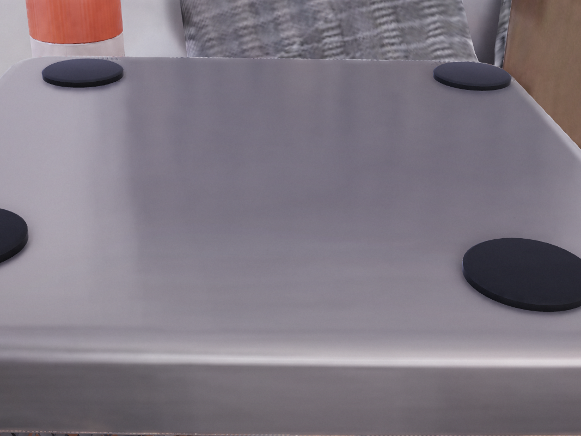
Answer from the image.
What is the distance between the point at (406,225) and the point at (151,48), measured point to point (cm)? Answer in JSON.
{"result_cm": 197.9}
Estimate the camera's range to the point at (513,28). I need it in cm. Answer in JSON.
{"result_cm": 34.5}
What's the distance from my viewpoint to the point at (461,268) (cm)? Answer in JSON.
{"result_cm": 6.5}
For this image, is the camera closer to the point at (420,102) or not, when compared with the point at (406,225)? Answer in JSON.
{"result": false}
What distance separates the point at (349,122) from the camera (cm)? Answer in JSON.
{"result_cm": 9.4}
